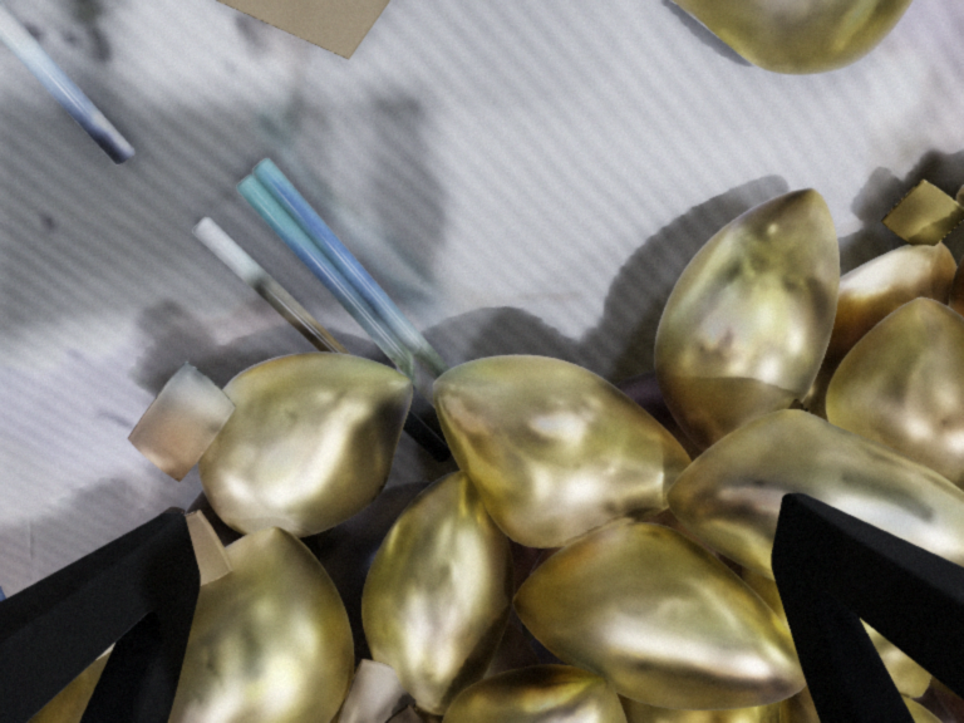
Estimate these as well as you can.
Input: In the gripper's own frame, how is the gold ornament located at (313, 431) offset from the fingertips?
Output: Left 52 millimetres, then down 52 millimetres, then forward 112 millimetres
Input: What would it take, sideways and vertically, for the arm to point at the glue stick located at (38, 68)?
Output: Left 126 millimetres, then up 52 millimetres
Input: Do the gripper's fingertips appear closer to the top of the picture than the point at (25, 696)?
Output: Yes
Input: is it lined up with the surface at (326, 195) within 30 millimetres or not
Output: No
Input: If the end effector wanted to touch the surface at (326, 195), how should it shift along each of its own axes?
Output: Left 49 millimetres, then up 11 millimetres, then forward 157 millimetres
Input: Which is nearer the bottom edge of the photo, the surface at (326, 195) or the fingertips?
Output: The fingertips
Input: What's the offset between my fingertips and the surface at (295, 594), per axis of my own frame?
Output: Left 53 millimetres, then down 85 millimetres, then forward 75 millimetres
